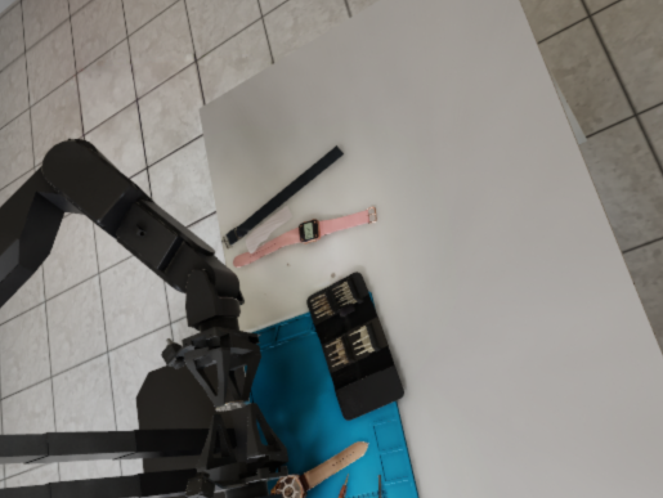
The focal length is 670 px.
- Estimate the camera's range to the pink digital watch at (313, 227). I need it in cm.
- That's 107.9cm.
- How far apart, point to point, are the dark strap at (313, 174) and the pink watch strap at (259, 252)? I need it in cm.
- They're about 16.0cm apart.
- What is the distance between the camera and the black bit case at (367, 346)? I need it in cm.
- Approximately 98.7cm.
- I want the depth gap: how far behind the surface at (258, 453) is the blue silicone work mat at (300, 382)? I need it in cm.
- by 18.7cm
- Judging by depth only, is the pink watch strap at (259, 252) nearer to the viewer than the rose gold watch at (357, 451)?
- No.
- I want to know how far the dark strap at (313, 174) is from the camera. I need it in cm.
- About 111.1cm from the camera.
- I'm trying to tell which is farther from the camera, the surface at (245, 442) or the surface at (270, 407).
- the surface at (245, 442)
- Can you measure the rose gold watch at (357, 451) to the surface at (332, 490)? I need it in cm.
- Best guess: 7.1cm.
